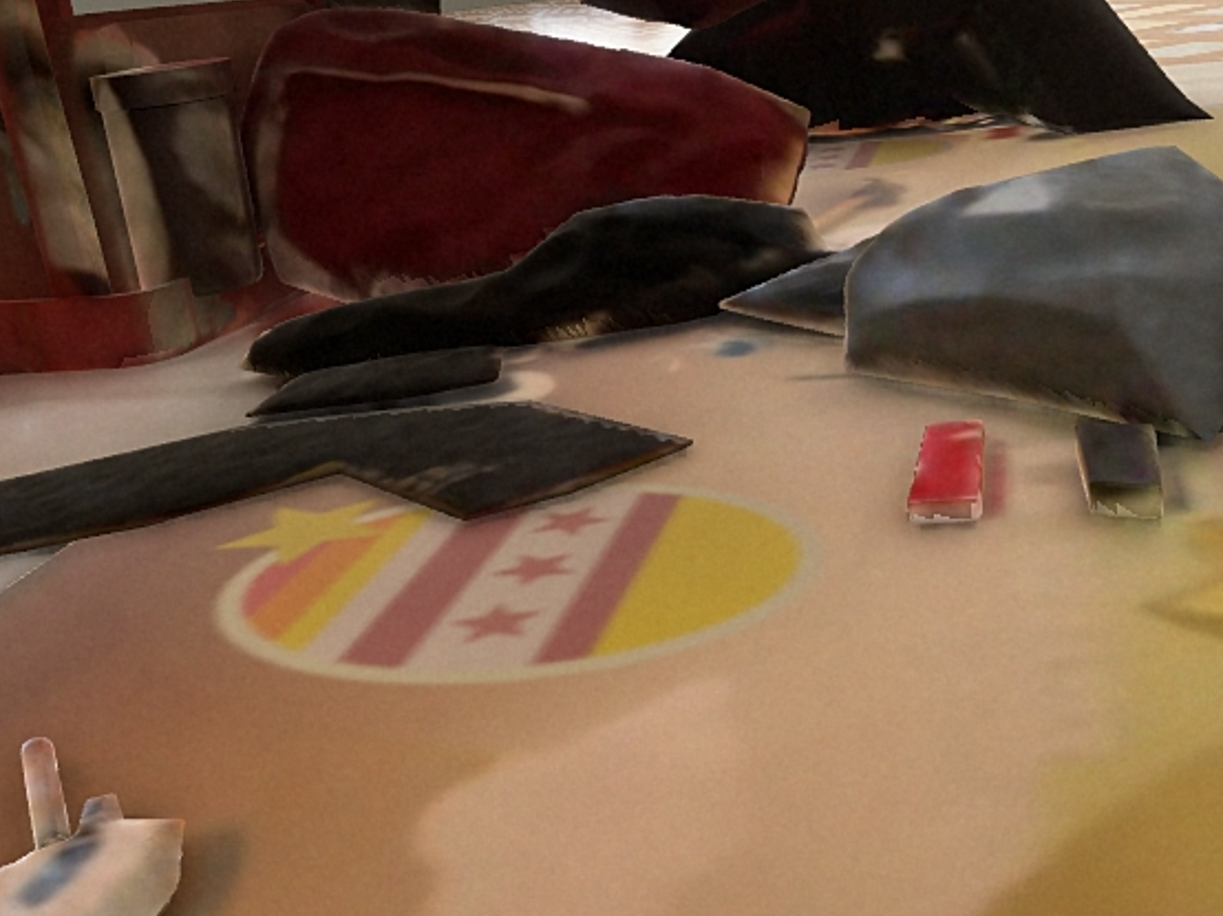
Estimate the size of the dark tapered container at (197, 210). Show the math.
Actual size ≈ 11.0 cm
Edges: (159, 64), (201, 295)
Size in the image = √((201 − 159)² + (295 − 64)²) = 235 px
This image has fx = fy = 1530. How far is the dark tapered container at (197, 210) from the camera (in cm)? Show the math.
Depth = focal length × actual size / size in the image = 1530 × 11.0 / 235 = 71.6 cm
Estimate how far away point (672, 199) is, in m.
0.72
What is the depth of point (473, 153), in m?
0.73
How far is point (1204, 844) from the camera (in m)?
0.26
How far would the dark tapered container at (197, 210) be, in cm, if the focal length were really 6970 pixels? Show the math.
Depth = focal length × actual size / size in the image = 6970 × 11.0 / 235 = 326.3 cm
